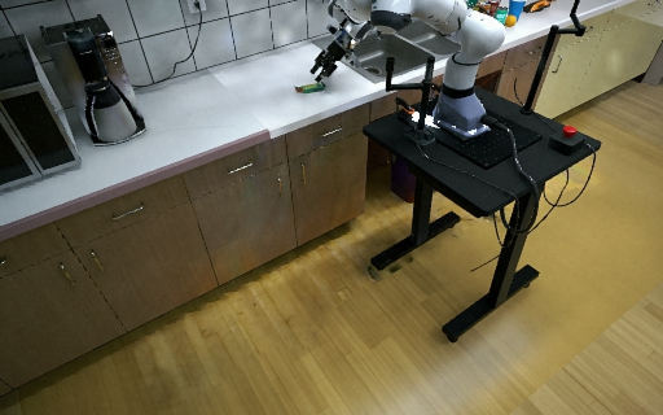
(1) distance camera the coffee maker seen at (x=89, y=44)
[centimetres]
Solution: 140
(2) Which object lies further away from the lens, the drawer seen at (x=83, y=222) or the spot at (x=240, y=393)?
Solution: spot at (x=240, y=393)
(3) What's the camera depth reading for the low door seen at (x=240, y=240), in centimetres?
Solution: 195
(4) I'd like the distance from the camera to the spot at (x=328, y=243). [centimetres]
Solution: 238
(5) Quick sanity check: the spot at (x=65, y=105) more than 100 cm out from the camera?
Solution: Yes
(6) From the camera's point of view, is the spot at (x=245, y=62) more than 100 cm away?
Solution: Yes
